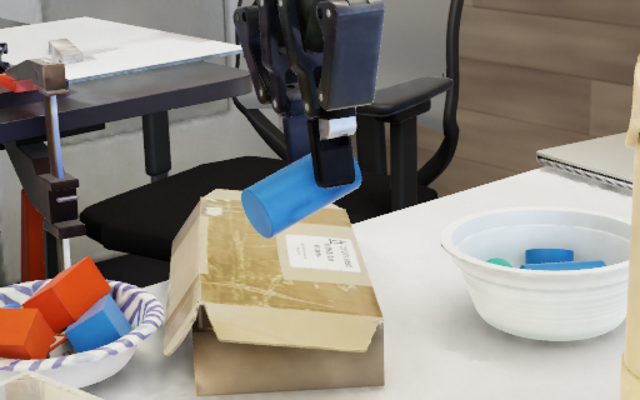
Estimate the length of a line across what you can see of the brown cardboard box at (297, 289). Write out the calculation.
Physical span ~ 14.8 cm
Endpoints: (167, 293), (373, 288)
Span in pixels = sqrt((373 - 167)**2 + (293 - 288)**2) = 206 px
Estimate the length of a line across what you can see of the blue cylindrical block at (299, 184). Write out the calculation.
Physical span ~ 3.0 cm
Endpoints: (288, 165), (315, 212)
Span in pixels = sqrt((315 - 288)**2 + (212 - 165)**2) = 54 px
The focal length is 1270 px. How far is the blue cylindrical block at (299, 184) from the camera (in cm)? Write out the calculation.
Depth = focal length * physical span / span in pixels = 1270 * 3.0 / 54 = 70.6 cm
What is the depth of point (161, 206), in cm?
210.3
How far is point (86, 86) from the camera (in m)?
1.04
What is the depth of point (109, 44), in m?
1.21
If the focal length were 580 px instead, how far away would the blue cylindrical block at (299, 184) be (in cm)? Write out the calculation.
Depth = focal length * physical span / span in pixels = 580 * 3.0 / 54 = 32.2 cm
